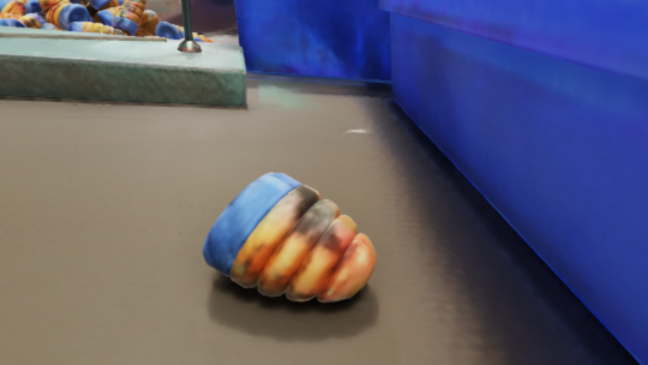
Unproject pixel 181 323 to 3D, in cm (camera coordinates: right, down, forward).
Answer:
(-2.8, 2.7, 7.3)

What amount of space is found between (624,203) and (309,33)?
0.24m

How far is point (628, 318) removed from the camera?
7.3 centimetres

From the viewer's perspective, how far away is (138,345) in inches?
2.65

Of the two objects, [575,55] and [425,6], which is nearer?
[575,55]

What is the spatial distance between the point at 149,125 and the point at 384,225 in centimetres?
11.7

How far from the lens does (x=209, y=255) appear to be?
7.3 centimetres

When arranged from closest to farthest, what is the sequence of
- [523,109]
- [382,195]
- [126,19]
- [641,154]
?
[641,154], [523,109], [382,195], [126,19]

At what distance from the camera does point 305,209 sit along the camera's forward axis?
77 mm

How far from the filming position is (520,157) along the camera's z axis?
0.10 m

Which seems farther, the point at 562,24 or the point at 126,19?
the point at 126,19

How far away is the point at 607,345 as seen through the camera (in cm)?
7.9

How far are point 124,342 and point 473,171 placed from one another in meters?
0.12

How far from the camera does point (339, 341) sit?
0.07 m

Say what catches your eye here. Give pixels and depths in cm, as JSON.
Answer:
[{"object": "green board", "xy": [88, 70], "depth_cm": 18.4}]

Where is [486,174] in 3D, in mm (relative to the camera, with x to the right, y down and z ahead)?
(54, -2, 127)

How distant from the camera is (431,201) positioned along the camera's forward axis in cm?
13.0

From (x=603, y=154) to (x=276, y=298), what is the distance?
0.07m
